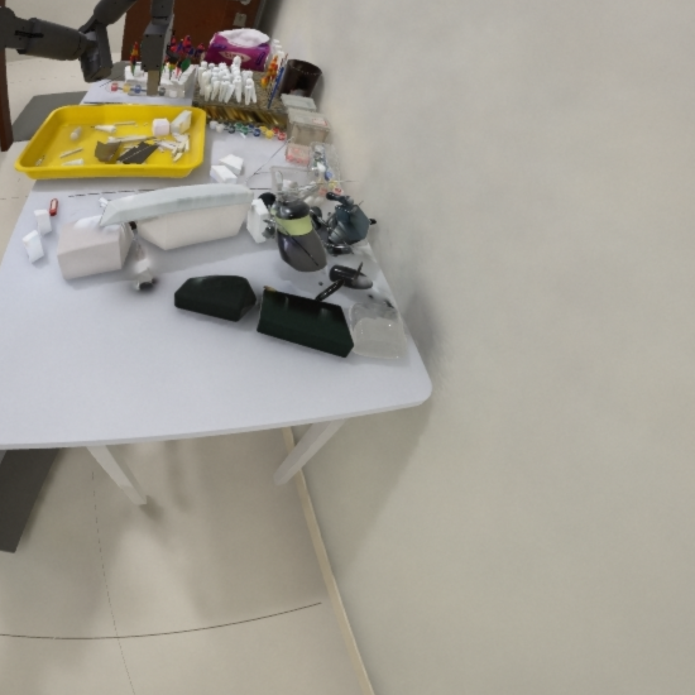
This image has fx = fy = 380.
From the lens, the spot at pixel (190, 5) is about 103.7 cm away.
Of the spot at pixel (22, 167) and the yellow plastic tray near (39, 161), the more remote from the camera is the yellow plastic tray near (39, 161).
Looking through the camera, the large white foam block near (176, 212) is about 44.9 cm away.
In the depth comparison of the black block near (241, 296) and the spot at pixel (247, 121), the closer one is the black block near (241, 296).
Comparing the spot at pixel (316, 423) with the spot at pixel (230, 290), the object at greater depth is the spot at pixel (316, 423).
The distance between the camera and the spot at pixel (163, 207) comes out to 42.5 cm.
